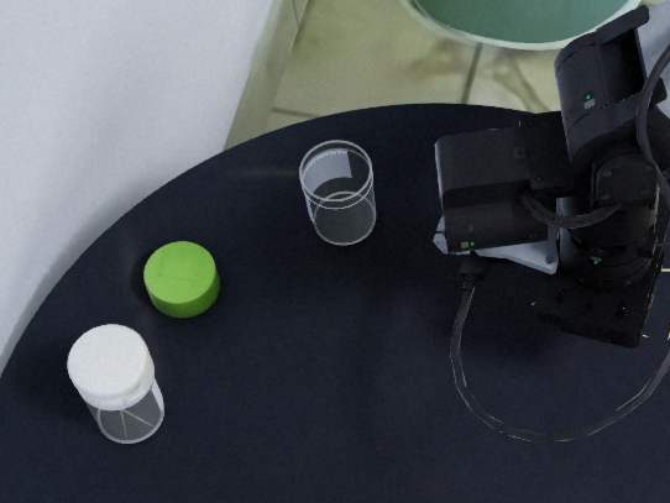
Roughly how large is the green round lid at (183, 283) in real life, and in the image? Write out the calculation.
Actual size ≈ 5.3 cm
Opposite edges: (170, 243), (194, 316)
Size in the image = √((194 - 170)² + (316 - 243)²) = 77 px
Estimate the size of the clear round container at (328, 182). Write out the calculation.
Actual size ≈ 7.5 cm
Opposite edges: (331, 141), (346, 244)
Size in the image = √((346 - 331)² + (244 - 141)²) = 104 px
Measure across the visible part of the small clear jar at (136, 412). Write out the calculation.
Actual size ≈ 4.5 cm
Opposite edges: (98, 425), (164, 404)
Size in the image = √((164 - 98)² + (425 - 404)²) = 69 px
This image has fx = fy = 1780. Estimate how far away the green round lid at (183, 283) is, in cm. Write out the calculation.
Distance = focal length · actual size / size in the image = 1780 · 5.3 / 77 = 122.5 cm
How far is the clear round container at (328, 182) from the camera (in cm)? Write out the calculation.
Distance = focal length · actual size / size in the image = 1780 · 7.5 / 104 = 128.4 cm
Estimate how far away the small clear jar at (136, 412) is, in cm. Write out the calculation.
Distance = focal length · actual size / size in the image = 1780 · 4.5 / 69 = 116.1 cm
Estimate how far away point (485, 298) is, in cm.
123.3
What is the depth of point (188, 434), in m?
1.189
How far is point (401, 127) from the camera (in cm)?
129.8
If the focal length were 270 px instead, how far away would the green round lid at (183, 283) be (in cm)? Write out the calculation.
Distance = focal length · actual size / size in the image = 270 · 5.3 / 77 = 18.6 cm
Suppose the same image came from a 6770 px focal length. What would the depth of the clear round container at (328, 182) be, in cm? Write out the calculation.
Distance = focal length · actual size / size in the image = 6770 · 7.5 / 104 = 488.2 cm
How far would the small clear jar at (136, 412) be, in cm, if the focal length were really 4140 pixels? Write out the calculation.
Distance = focal length · actual size / size in the image = 4140 · 4.5 / 69 = 270.0 cm
